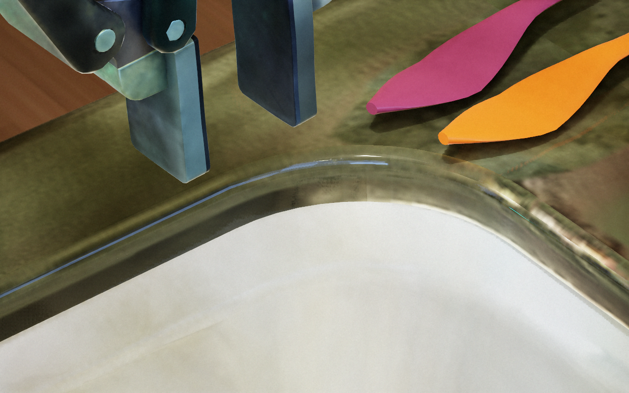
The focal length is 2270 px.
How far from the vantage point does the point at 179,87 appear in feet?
1.615

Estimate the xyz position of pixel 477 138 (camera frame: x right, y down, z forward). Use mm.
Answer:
(62, -22, 864)

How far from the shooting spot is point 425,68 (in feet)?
2.988

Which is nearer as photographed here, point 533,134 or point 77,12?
point 77,12

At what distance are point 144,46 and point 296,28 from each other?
0.040 m

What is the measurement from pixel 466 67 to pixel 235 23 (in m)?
0.392

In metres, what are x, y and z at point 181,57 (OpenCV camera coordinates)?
(-0.029, -0.030, 0.489)

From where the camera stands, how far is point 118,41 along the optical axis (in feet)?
1.542

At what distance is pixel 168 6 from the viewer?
47.5 centimetres

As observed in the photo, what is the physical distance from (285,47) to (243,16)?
0.015m

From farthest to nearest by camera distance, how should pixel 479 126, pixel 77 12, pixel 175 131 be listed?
pixel 479 126, pixel 175 131, pixel 77 12

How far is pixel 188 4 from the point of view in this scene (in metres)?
0.479

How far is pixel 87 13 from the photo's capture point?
461 mm

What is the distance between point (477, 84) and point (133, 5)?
438 millimetres

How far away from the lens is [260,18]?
516 millimetres

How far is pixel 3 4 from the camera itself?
46.6 cm

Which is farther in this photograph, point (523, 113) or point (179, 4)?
point (523, 113)

